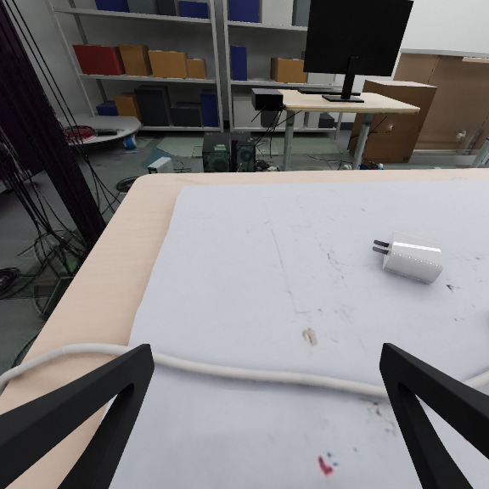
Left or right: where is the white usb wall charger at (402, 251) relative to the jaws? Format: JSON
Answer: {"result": "right"}
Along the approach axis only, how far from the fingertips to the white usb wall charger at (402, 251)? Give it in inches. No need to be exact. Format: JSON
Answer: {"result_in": 6}
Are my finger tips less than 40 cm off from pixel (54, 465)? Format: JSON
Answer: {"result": true}
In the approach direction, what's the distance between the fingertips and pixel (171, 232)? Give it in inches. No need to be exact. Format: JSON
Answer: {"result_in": 8}
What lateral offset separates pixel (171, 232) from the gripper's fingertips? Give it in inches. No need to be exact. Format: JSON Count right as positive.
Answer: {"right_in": -5}
